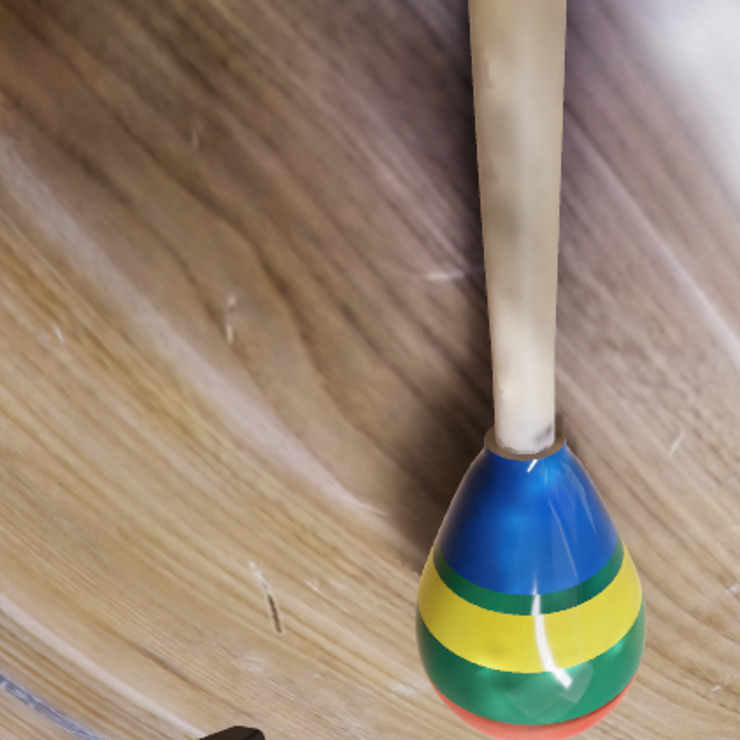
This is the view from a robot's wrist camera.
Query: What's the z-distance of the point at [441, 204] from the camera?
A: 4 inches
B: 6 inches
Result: B
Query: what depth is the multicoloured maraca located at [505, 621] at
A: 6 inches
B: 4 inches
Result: A
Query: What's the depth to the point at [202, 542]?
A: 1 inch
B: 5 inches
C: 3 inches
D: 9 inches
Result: D
